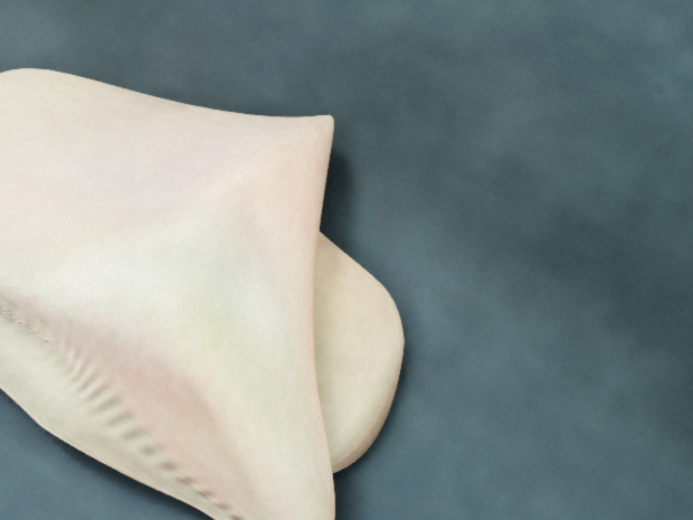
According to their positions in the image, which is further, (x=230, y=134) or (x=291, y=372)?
(x=230, y=134)

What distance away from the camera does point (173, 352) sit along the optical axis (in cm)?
19.1

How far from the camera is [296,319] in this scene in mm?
208

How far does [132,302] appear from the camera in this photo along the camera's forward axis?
19.2cm

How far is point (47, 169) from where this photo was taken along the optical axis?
0.226 m

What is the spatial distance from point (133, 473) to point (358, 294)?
0.250 feet

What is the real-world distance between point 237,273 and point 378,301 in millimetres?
48

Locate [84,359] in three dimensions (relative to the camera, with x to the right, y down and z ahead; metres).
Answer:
(-0.066, 0.025, 0.211)

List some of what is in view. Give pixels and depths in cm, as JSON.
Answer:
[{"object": "pale cloth", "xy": [32, 242], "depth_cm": 21.0}]

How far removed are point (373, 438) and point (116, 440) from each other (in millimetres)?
66

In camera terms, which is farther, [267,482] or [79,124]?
[79,124]

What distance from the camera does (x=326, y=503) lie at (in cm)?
20.1

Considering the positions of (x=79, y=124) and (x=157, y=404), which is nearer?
(x=157, y=404)

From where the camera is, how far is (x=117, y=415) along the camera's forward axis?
0.211 metres

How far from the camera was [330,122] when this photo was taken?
24.5 centimetres

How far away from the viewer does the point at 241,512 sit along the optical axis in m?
0.206

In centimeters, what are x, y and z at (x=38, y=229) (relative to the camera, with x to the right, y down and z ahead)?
(-7.8, -0.8, 21.3)

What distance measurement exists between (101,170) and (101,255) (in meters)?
0.033
